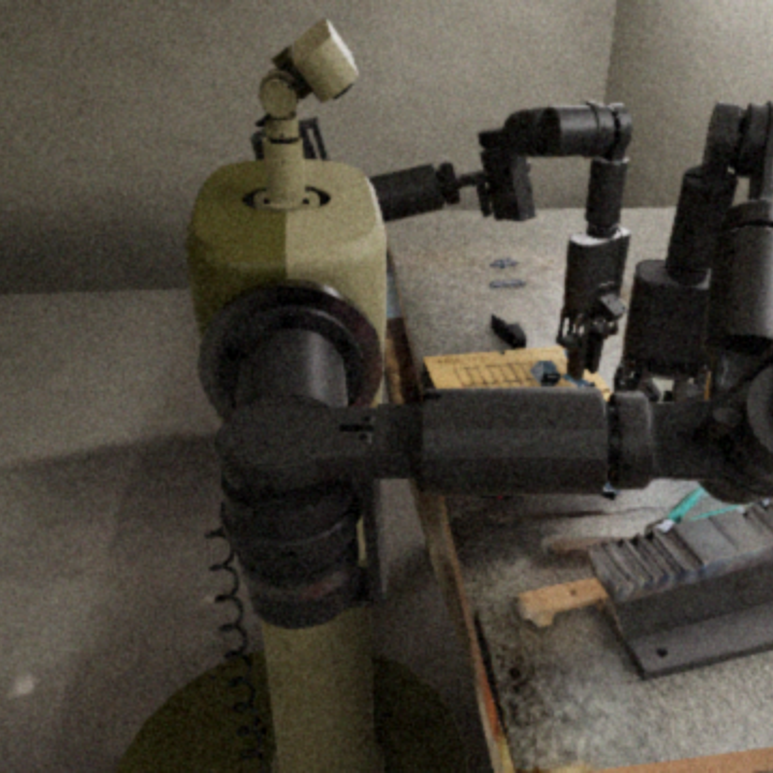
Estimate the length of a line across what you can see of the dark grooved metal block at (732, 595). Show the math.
Real span ≈ 14.2 cm
Edges: (713, 515), (747, 656)
Span in the image = √((747 - 713)² + (656 - 515)²) = 145 px
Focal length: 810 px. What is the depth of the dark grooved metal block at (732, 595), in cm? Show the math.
Distance from the camera = focal length × real span / span in the image = 810 × 14.2 / 145 = 79.3 cm
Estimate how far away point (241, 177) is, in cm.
90.7
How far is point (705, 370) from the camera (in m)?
0.830
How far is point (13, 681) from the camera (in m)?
1.903
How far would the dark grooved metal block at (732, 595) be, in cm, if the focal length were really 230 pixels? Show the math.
Distance from the camera = focal length × real span / span in the image = 230 × 14.2 / 145 = 22.5 cm
